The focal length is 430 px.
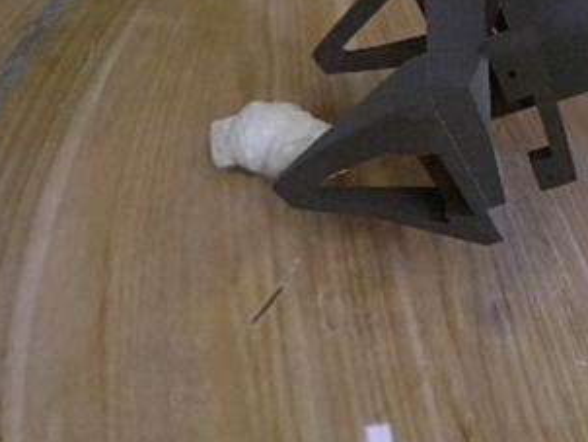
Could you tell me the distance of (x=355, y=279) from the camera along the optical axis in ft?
0.63

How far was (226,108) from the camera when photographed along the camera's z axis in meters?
0.25

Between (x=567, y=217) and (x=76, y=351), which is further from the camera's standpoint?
(x=567, y=217)

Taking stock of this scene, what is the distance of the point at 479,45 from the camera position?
0.09 metres

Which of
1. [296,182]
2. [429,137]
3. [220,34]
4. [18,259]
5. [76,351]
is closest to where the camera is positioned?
[429,137]

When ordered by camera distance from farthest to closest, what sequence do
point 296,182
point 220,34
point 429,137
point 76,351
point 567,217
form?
point 220,34 → point 567,217 → point 76,351 → point 296,182 → point 429,137

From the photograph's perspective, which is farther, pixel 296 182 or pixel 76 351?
pixel 76 351

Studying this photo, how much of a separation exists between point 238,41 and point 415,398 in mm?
253

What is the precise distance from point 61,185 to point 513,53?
0.723 feet

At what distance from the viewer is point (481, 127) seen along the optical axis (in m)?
0.09

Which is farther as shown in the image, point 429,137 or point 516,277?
point 516,277

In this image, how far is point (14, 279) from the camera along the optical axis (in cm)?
18.2

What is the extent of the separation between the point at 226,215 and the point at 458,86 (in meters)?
0.14

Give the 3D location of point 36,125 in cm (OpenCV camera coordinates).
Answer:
(-16.6, -5.1, 23.6)

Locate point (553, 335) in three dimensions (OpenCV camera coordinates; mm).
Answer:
(120, 60, 175)

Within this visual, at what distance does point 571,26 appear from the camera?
98 millimetres

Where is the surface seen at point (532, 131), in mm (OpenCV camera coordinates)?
(162, -60, 257)

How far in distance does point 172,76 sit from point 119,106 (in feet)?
0.13

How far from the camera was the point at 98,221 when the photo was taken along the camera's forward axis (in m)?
0.20

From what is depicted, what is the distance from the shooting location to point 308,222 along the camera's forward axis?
0.686ft

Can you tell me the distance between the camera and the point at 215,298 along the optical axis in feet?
0.61

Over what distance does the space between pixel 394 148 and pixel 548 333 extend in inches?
5.44

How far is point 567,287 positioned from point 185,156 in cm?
21.5
